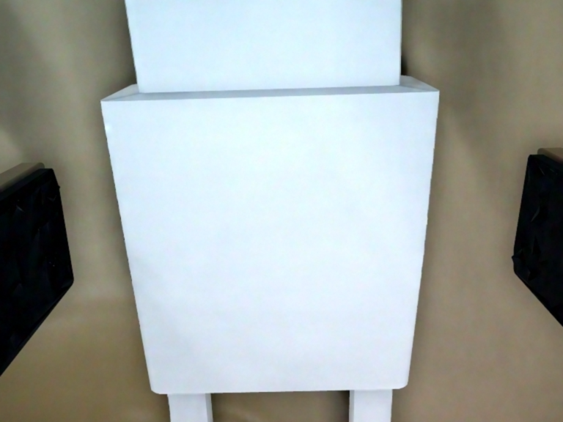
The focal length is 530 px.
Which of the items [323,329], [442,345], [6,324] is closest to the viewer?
[6,324]

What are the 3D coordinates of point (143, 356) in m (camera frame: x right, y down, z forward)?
(-0.033, 0.034, 0.125)

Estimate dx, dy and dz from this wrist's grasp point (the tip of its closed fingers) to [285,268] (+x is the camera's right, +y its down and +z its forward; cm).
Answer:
(-0.1, 0.9, 0.1)

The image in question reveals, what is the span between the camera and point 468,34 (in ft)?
0.33

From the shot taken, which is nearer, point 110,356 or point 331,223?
point 331,223

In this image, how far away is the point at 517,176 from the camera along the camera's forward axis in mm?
110

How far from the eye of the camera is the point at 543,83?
0.339ft

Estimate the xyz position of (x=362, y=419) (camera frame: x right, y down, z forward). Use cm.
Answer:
(1.7, 4.5, 11.4)

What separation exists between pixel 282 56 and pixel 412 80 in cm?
2.5

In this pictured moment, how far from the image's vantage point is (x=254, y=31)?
79 millimetres

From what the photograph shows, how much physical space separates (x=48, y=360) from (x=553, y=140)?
0.401 feet

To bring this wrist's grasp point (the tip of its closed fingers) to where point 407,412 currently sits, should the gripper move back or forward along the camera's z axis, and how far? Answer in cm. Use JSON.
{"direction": "forward", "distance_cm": 3.7}

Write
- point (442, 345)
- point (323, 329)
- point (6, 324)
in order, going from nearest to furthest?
point (6, 324) < point (323, 329) < point (442, 345)

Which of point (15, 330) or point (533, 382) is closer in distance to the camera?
point (15, 330)

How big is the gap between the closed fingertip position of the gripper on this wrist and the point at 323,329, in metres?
0.02

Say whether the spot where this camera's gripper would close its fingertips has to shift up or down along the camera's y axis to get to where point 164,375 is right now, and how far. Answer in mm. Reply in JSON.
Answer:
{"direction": "down", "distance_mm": 31}

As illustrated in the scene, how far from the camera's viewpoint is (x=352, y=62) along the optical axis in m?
0.08

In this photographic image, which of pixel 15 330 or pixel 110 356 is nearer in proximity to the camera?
pixel 15 330

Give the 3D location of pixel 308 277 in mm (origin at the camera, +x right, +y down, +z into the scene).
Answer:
(5, 12, 96)

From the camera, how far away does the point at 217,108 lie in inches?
3.25

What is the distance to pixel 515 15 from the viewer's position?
99 mm

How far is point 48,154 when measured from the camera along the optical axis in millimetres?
108

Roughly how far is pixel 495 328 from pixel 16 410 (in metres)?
0.12

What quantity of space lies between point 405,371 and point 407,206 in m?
0.04

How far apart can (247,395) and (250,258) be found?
2.01 inches

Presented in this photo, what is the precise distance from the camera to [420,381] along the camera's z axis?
0.13m

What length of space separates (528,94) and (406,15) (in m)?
0.03
